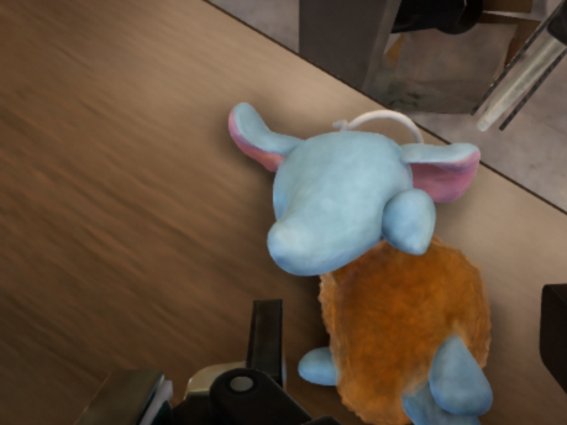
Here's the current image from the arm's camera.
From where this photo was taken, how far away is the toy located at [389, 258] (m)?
0.158
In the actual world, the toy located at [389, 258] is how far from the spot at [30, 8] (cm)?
13.5
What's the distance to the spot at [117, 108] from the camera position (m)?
0.196
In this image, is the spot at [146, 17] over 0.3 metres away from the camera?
No
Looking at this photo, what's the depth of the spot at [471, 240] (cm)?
18.8
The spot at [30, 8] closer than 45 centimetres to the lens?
Yes
